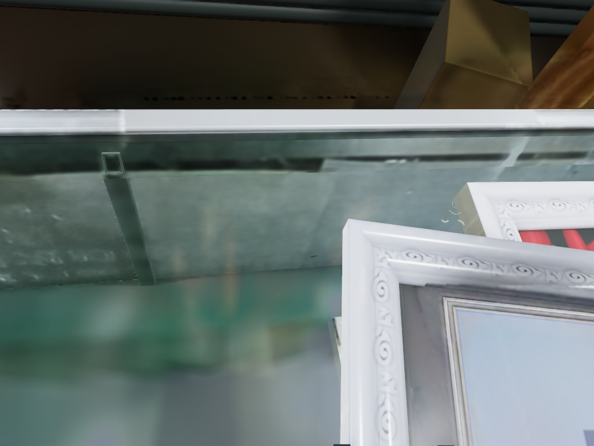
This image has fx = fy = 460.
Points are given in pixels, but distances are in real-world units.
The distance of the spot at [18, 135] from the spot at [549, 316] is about 32 centimeters.
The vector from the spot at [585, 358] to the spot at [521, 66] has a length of 107 centimeters.
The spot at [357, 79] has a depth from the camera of 192 centimeters.
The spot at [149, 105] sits 168 centimeters from the camera.
